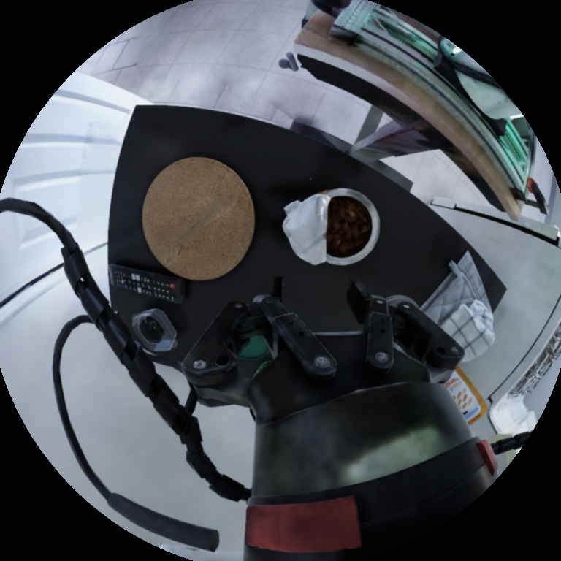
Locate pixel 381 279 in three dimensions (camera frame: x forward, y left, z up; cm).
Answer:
(29.5, -16.1, 0.2)

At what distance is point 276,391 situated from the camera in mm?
66

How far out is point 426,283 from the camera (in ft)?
0.969

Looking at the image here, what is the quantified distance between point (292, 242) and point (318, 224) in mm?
38

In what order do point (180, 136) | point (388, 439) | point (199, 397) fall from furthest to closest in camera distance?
point (180, 136) > point (199, 397) > point (388, 439)

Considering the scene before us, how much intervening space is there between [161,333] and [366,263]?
1.224 feet

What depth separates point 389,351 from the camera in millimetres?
75

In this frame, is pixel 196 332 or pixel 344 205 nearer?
pixel 344 205

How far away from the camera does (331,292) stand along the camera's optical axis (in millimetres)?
308

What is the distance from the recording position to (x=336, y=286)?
30.4cm

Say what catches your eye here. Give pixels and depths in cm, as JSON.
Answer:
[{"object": "tin", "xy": [313, 225], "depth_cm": 19.4}, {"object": "black remote control", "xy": [146, 283], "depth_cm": 29.1}, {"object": "round cork board", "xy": [216, 229], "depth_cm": 26.2}]

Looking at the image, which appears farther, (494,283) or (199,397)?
(494,283)

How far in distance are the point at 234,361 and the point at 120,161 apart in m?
0.369

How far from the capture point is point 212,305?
0.327m

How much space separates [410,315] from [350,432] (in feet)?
0.331

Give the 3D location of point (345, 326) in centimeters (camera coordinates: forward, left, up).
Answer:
(33.5, -11.4, -8.0)

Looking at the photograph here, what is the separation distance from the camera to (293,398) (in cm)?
6.3

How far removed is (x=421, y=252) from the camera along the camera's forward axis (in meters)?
0.272
